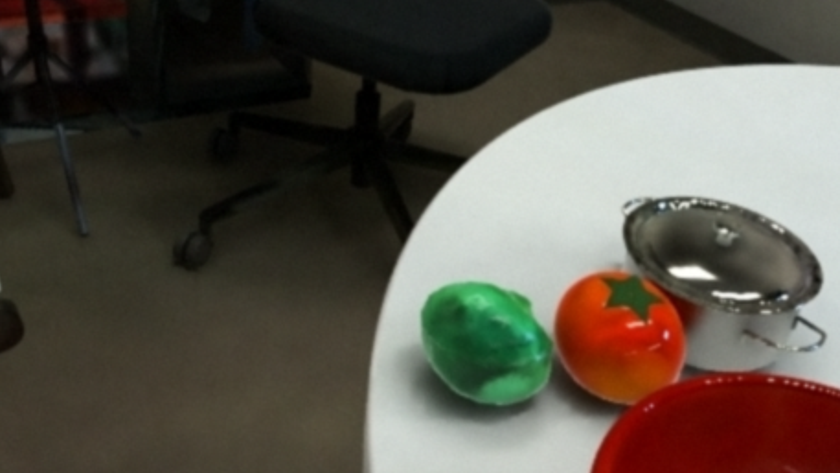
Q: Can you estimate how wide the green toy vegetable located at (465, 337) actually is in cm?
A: 5.7
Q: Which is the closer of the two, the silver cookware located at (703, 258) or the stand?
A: silver cookware
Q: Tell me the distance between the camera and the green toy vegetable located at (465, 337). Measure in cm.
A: 38.0
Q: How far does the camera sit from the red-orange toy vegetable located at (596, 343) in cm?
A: 39.7
